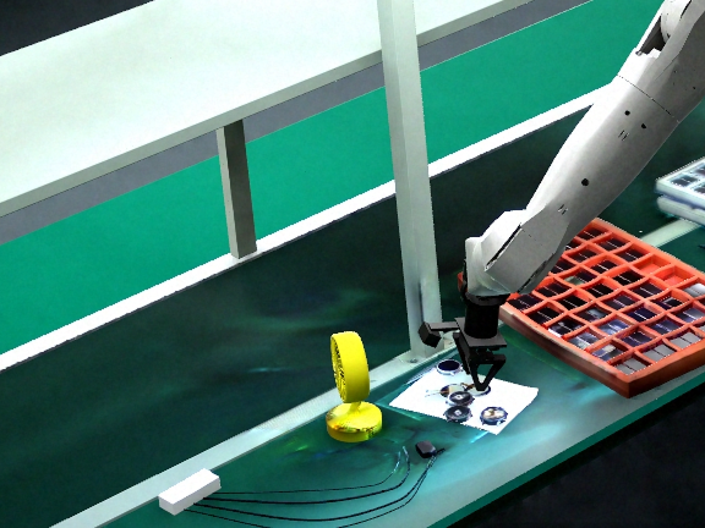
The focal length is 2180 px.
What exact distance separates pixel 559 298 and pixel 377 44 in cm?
62.9

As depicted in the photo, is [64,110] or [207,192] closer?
[64,110]

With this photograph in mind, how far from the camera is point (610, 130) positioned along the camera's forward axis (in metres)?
3.117

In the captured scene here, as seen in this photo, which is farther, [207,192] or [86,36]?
[207,192]

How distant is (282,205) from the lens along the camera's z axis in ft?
14.618

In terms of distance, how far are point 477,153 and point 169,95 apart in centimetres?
119.5

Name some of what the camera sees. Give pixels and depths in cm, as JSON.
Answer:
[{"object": "orange tray", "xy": [654, 268], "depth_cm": 406.9}, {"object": "white metal post", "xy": [415, 157], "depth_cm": 370.0}]

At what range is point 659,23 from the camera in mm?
3176

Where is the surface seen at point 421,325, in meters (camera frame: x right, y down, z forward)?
(0.117, 0.105, 3.709)

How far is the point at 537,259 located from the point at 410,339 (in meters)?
0.745

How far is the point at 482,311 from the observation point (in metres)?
3.666

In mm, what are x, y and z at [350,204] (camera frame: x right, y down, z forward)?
(-4, -120, 4423)

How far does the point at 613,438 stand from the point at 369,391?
1.355ft

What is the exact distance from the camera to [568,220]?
314.1cm

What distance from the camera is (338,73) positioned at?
3590mm

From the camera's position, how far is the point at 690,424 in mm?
5045

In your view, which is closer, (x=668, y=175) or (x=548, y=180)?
(x=548, y=180)

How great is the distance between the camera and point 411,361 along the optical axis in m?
3.857
